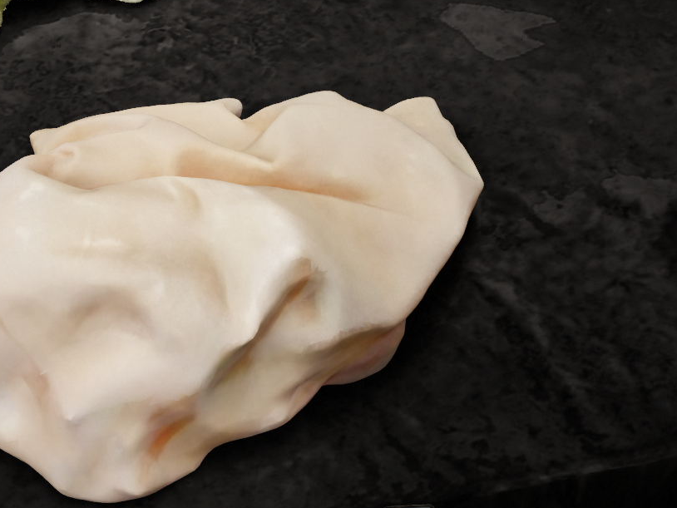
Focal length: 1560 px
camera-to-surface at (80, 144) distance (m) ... 0.612
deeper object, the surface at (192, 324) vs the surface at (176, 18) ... surface at (176, 18)
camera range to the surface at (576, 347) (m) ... 0.641
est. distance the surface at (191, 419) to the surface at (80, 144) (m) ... 0.117
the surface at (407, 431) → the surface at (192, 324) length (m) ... 0.112
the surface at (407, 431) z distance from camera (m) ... 0.626
